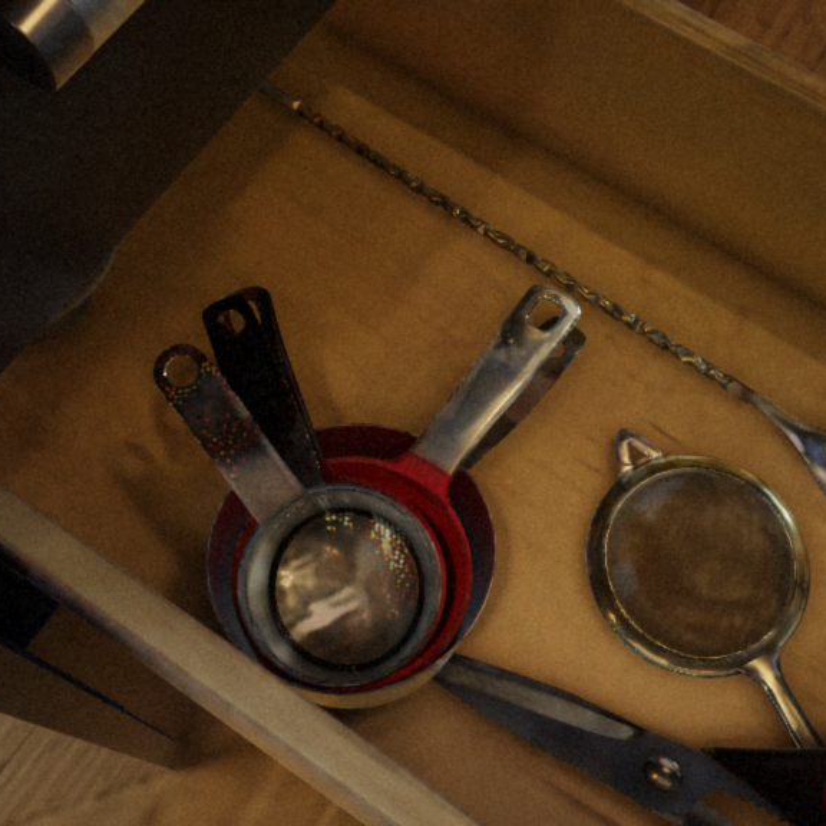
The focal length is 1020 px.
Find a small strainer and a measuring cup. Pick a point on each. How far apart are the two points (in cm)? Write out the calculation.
Small strainer: at (727, 574), depth ≈ 33.5 cm
Measuring cup: at (352, 548), depth ≈ 32.2 cm
Offset in the image plane ≈ 12.4 cm
Depth offset = 33.5 - 32.2 = 1.3 cm
Straight-line distance = √(offset in the image plane² + depth offset²) = √(12.4² + 1.3²) = 12.5 cm
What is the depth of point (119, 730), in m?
0.600
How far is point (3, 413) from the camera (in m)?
0.369
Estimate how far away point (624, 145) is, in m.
0.391
